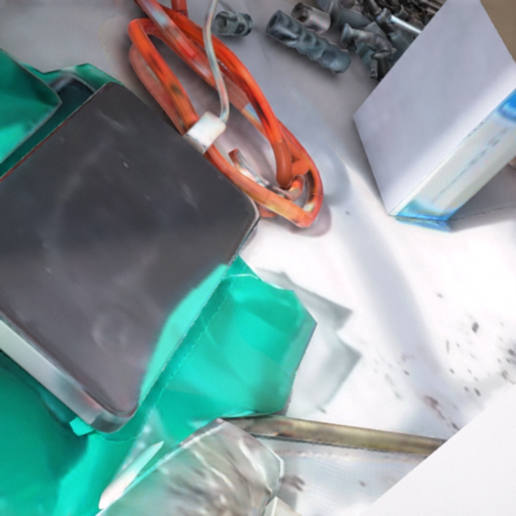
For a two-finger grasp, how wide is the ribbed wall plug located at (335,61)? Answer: Roughly 1.1 centimetres.
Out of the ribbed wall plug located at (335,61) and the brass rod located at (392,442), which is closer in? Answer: The brass rod.
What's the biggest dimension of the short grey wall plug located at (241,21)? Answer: Roughly 1.7 centimetres.
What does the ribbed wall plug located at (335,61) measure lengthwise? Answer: Roughly 4.3 centimetres.
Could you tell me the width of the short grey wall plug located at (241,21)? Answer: Roughly 1.1 centimetres.
